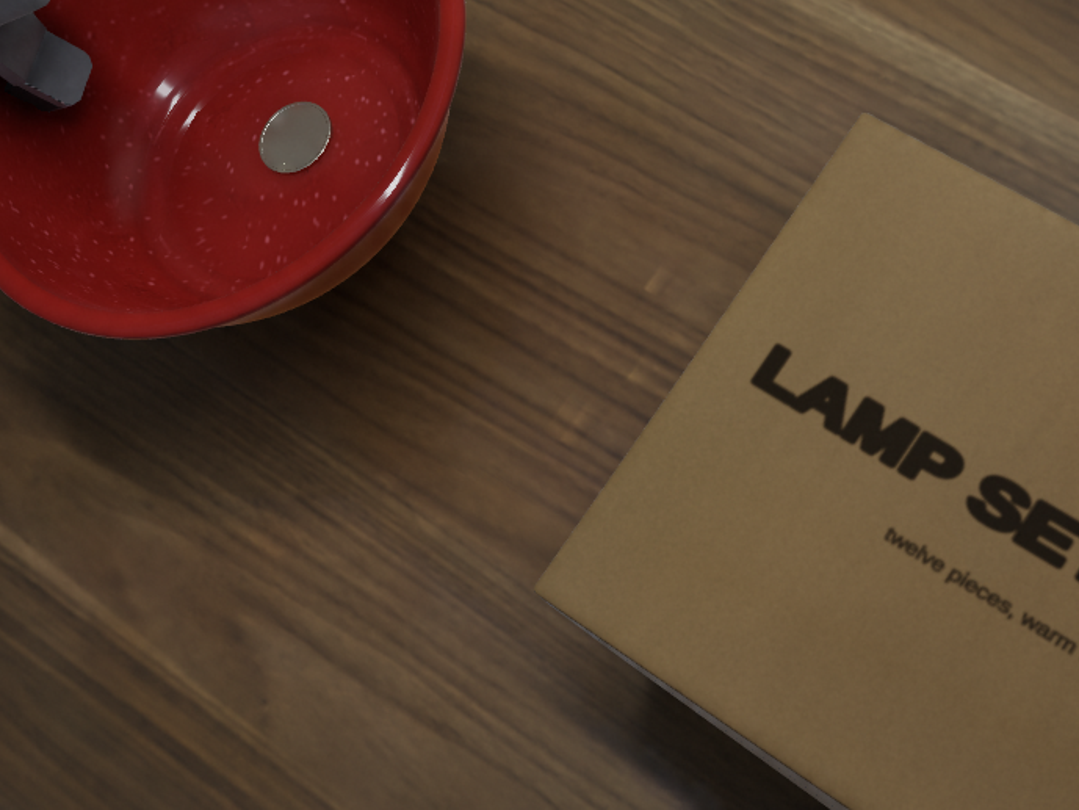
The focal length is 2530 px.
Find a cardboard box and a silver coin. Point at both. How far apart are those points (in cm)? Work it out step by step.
Cardboard box: pixel (935, 431), depth ≈ 61.6 cm
Silver coin: pixel (293, 124), depth ≈ 76.7 cm
Gap in the image plane ≈ 19.8 cm
Depth gap = 76.7 - 61.6 = 15.1 cm
Total distance = √(gap in the image plane² + depth gap²) = √(19.8² + 15.1²) = 24.9 cm
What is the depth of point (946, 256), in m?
0.633
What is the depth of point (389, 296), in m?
0.788
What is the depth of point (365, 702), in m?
0.737
